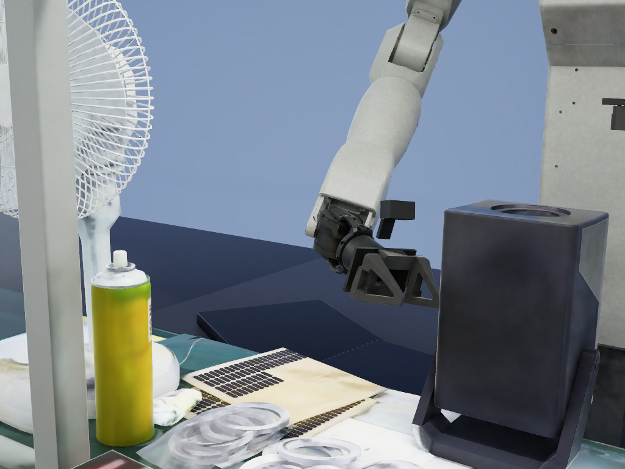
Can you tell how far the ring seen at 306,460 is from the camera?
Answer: approximately 786 mm
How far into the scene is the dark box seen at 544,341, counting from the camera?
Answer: approximately 807 mm
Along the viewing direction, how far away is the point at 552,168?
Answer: approximately 1138 mm
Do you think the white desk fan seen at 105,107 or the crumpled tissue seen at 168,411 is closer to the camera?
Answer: the white desk fan
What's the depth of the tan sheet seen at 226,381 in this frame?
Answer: approximately 1057 mm
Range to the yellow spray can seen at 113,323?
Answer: approximately 855 mm
